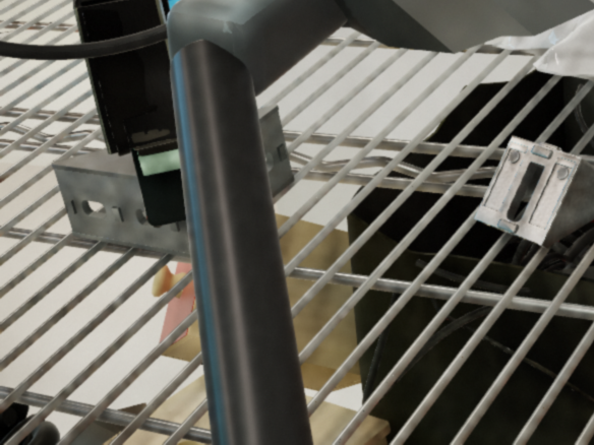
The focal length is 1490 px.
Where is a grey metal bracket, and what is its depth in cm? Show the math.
Position in the image: (579, 194)
Endpoints: (534, 243), (575, 155)
Size in the image = √((575 - 534)² + (243 - 155)²) = 97 px
True size ≈ 3.9 cm
Distance = focal length · true size / size in the image = 1490 · 3.9 / 97 = 59.9 cm
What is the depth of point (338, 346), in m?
0.957
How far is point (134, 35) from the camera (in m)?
0.496
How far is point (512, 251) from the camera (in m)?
0.988
